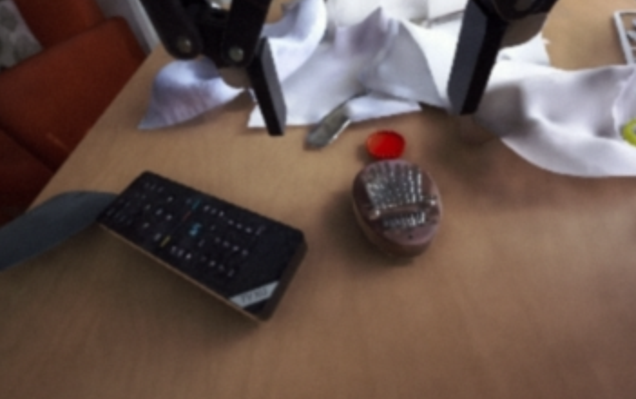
Seen from the camera, of the round wooden kalimba @ (383, 211) and the crumpled napkin @ (555, 122) the further one is the crumpled napkin.
Seen from the camera, of the surface at (8, 15) and the surface at (183, 156) the further one is the surface at (8, 15).
Seen from the camera, of the surface at (459, 311) and the surface at (131, 91) the further one is the surface at (131, 91).
